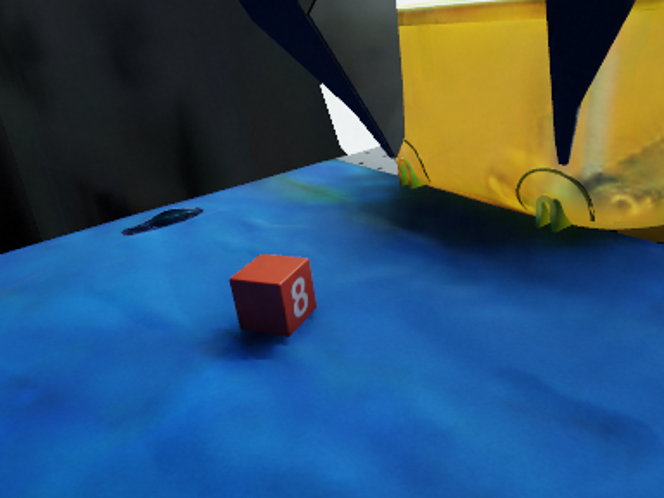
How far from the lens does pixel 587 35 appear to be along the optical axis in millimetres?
138

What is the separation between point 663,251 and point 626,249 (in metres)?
0.019

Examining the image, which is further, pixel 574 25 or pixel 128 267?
pixel 128 267

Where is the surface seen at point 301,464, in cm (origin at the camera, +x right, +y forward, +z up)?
(-1.1, 20.3, -7.6)

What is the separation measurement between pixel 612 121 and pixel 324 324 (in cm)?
18.9

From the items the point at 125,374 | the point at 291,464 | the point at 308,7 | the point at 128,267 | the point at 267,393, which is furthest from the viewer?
the point at 128,267

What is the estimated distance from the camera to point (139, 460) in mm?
220

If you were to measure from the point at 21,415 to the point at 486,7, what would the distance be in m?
0.311

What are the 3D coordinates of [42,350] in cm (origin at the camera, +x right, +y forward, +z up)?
(-15.0, 30.7, -5.3)

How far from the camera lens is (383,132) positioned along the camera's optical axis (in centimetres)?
20.8

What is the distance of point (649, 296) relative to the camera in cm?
26.8

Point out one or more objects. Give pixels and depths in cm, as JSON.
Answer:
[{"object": "red cube", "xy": [261, 306], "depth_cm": 28.1}]

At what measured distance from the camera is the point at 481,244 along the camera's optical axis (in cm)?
35.3

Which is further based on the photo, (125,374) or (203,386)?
(125,374)

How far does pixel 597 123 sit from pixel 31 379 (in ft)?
1.038

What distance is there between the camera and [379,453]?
0.204 metres

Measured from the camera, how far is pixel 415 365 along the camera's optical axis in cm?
24.8

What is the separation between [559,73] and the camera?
5.98 inches
